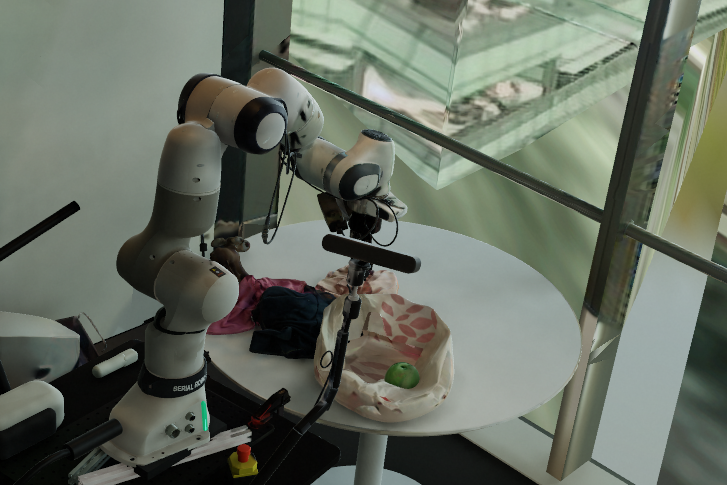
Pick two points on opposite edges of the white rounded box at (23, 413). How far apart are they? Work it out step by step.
Real size ≈ 12.0 cm
Edges: (10, 390), (38, 441)
Size in pixels = √((38 − 10)² + (441 − 390)²) = 58 px
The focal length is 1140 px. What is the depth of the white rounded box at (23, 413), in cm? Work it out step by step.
Distance from the camera = focal length × real size ÷ size in pixels = 1140 × 12.0 ÷ 58 = 235.9 cm
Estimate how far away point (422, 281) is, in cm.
308.3
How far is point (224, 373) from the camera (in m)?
2.582
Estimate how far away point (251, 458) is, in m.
2.217
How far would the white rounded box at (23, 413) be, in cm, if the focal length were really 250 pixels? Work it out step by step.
Distance from the camera = focal length × real size ÷ size in pixels = 250 × 12.0 ÷ 58 = 51.7 cm
